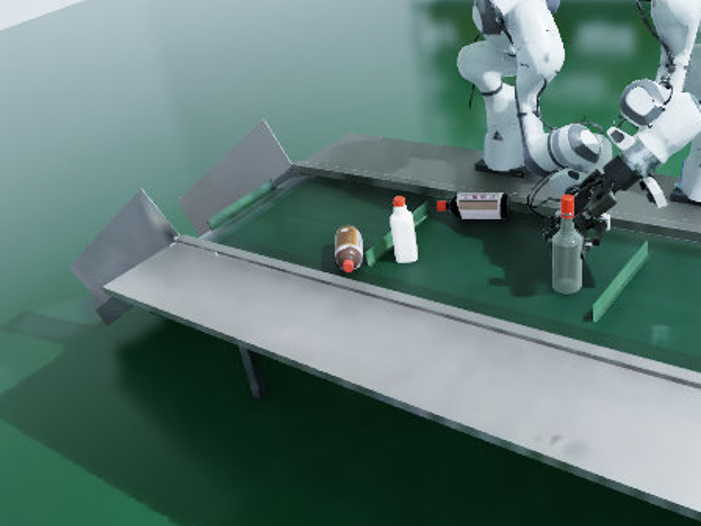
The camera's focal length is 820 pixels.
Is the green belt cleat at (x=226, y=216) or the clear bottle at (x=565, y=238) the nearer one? clear bottle
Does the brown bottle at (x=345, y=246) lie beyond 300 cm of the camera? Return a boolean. False
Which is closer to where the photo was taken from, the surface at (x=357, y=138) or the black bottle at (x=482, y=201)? black bottle at (x=482, y=201)
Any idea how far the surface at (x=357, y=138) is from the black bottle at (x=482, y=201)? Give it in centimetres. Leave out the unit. 83
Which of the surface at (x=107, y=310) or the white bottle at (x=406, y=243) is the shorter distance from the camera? white bottle at (x=406, y=243)
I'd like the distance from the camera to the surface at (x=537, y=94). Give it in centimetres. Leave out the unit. 203
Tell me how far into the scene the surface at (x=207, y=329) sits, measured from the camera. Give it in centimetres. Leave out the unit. 207
